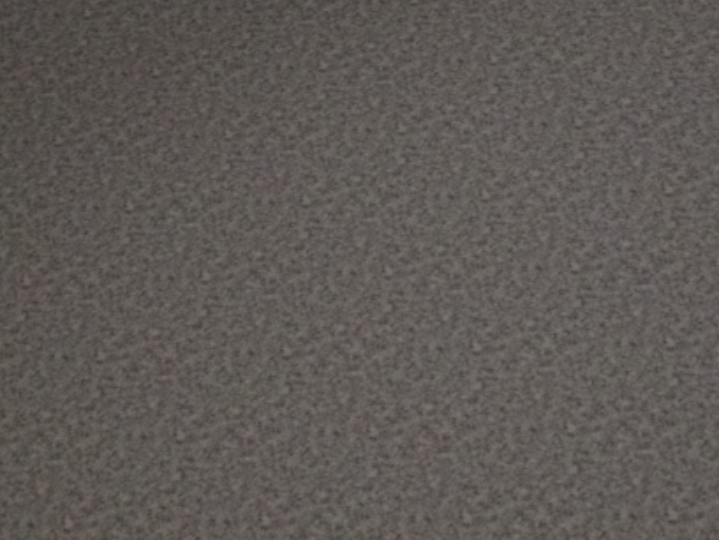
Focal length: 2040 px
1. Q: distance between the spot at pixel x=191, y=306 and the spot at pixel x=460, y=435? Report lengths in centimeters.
About 39 cm.
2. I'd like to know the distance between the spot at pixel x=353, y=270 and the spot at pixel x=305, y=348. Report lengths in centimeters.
About 12 cm.
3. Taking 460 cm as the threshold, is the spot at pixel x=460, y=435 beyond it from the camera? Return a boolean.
False
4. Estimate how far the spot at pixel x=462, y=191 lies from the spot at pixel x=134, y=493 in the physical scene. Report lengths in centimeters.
About 55 cm.
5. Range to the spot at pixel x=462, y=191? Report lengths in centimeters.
About 253 cm.
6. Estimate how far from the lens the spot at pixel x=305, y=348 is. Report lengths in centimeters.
About 243 cm.
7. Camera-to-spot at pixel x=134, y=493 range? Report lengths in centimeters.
About 235 cm.
